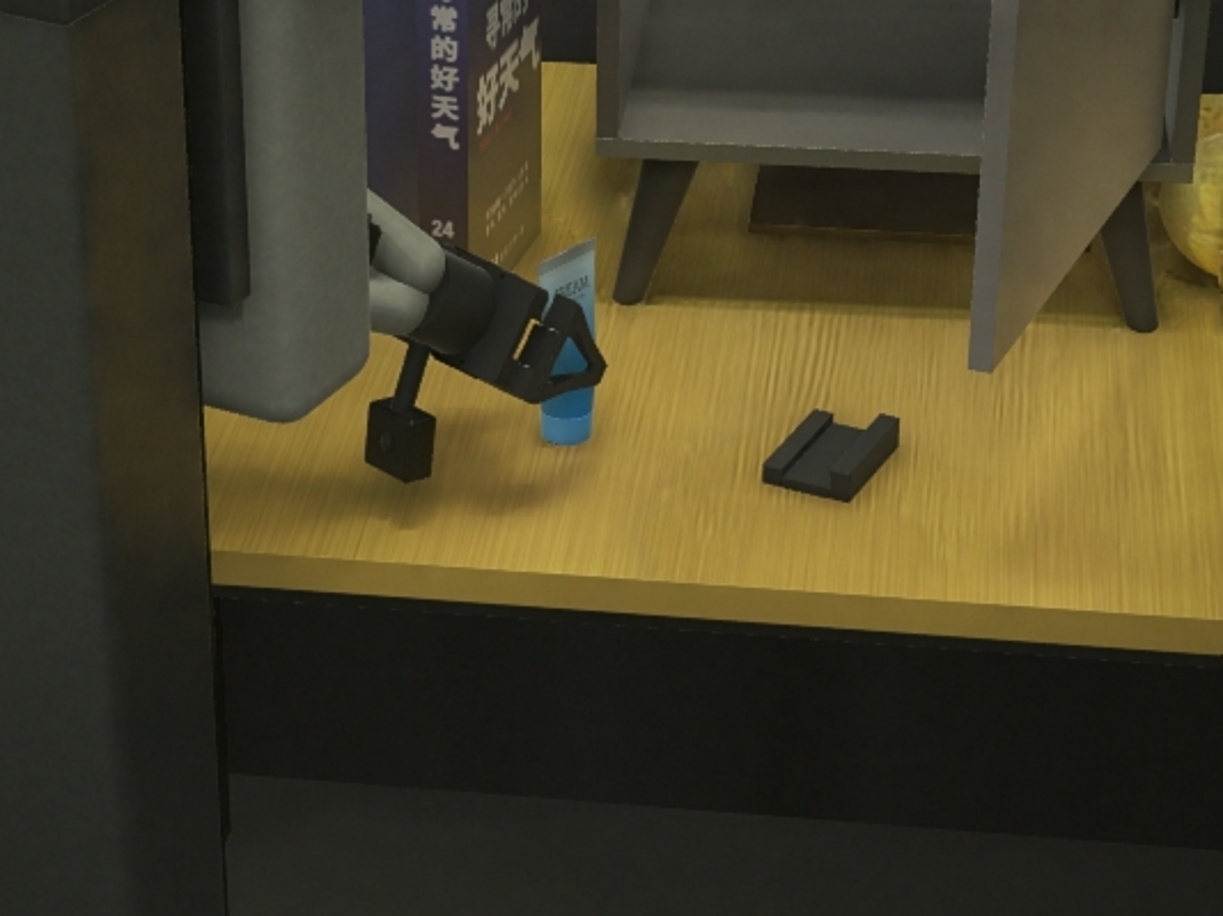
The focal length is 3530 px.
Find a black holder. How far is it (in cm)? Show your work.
Pixel: (820, 467)
Edges: (775, 451), (885, 459)
Span in the image = √((885 - 775)² + (459 - 451)²) = 110 px
True span ≈ 6.9 cm
Distance from the camera = focal length × true span / span in the image = 3530 × 6.9 / 110 = 221.4 cm
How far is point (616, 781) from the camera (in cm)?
312.2
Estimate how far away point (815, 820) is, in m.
3.179
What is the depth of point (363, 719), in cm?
312.9
